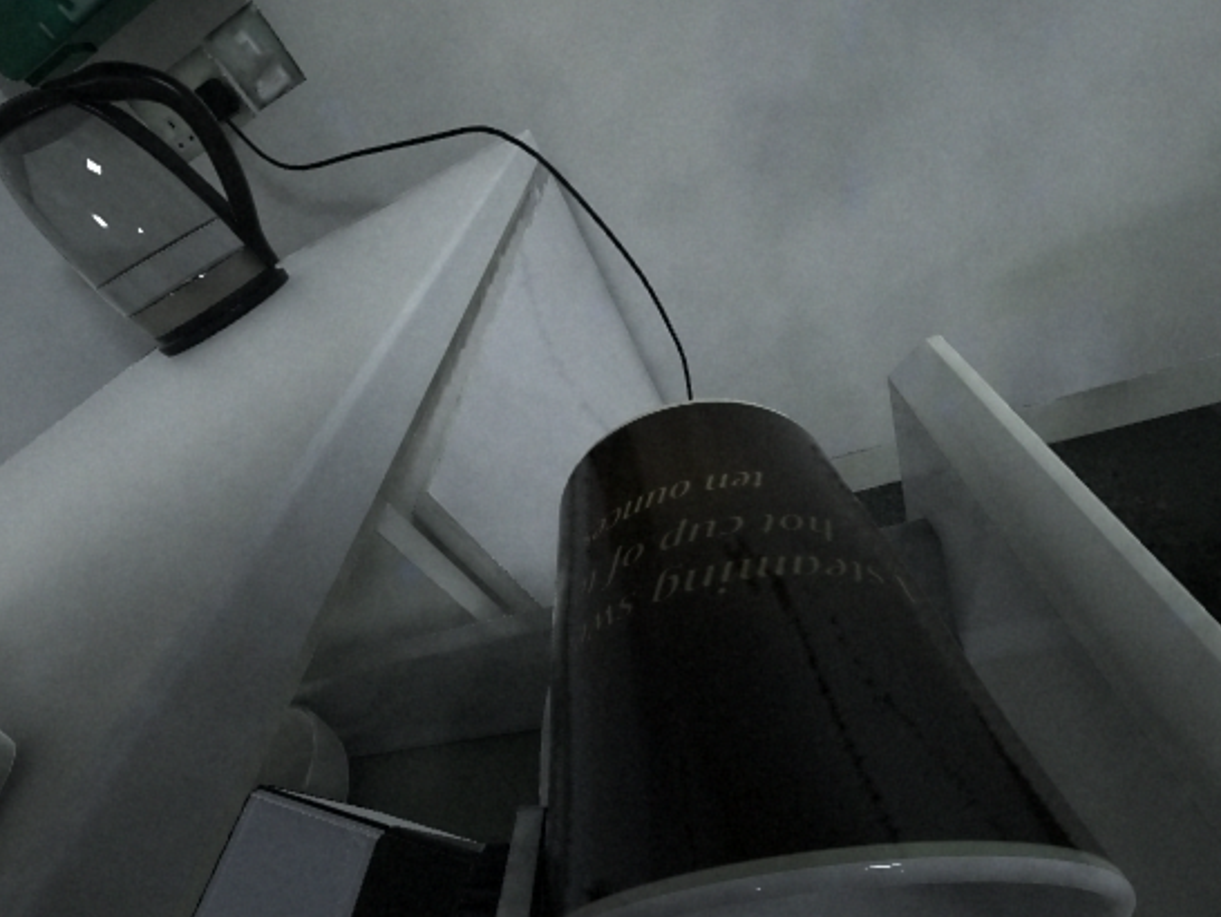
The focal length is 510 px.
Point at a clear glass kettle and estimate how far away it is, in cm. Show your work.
Position in the image: (175, 244)
Edge pixels: (57, 250), (216, 119)
Apparent size = √((216 - 57)² + (250 - 119)²) = 206 px
True size ≈ 19.8 cm
Depth = focal length · true size / apparent size = 510 · 19.8 / 206 = 49.0 cm
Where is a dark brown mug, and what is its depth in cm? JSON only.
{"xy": [701, 745], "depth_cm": 7.0}
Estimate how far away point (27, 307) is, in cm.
59.7
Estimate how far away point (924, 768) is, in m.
0.06
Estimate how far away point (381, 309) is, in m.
0.31
